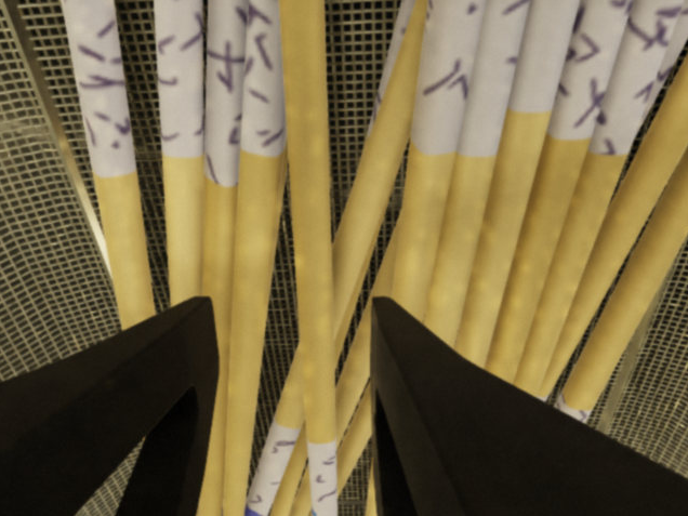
Operator: what depth is the chopstick at (311, 199) at
Roughly is fine. Spell it out.
Robot: Ten centimetres.
Operator: checking depth order, the metal mesh basket at (56, 122) or the point at (375, 312) nearer the camera?
Robot: The point at (375, 312).
Operator: Is the point at (77, 501) in excess of 4 centimetres from the lens? Answer yes or no.
Robot: Yes.
